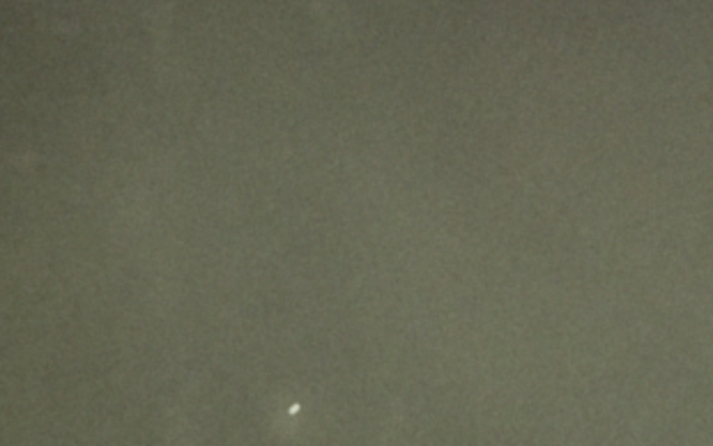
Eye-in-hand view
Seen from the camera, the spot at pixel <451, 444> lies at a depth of 231mm.
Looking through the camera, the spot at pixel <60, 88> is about 255mm away.
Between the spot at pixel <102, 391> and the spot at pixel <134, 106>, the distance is 46mm.
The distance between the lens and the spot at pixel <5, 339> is 233mm.
